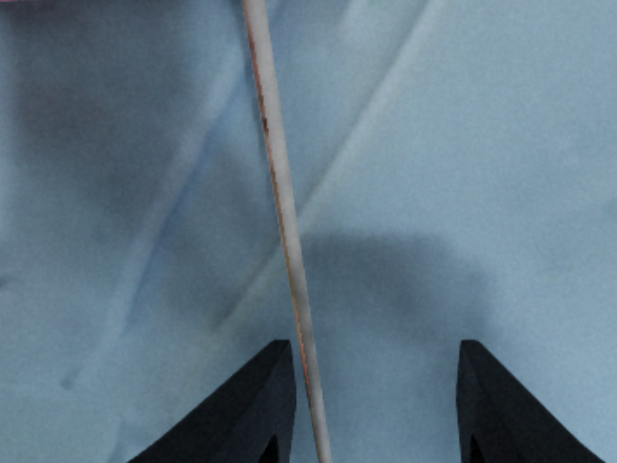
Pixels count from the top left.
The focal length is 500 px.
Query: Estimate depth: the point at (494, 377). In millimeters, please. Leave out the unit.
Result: 65
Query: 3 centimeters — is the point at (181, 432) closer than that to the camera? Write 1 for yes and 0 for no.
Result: 0
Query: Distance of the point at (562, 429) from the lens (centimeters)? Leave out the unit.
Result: 5.1
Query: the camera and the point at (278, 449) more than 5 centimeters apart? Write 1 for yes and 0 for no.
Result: 1
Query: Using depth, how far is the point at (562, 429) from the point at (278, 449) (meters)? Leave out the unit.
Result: 0.043
